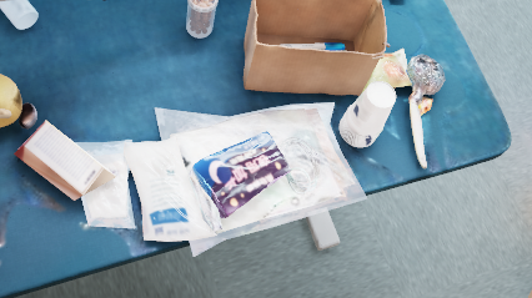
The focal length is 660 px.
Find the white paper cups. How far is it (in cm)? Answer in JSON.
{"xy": [360, 116], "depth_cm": 116.9}
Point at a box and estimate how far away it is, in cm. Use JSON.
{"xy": [344, 70], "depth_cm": 120.6}
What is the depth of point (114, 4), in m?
1.295
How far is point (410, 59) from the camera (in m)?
1.360
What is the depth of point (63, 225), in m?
1.086
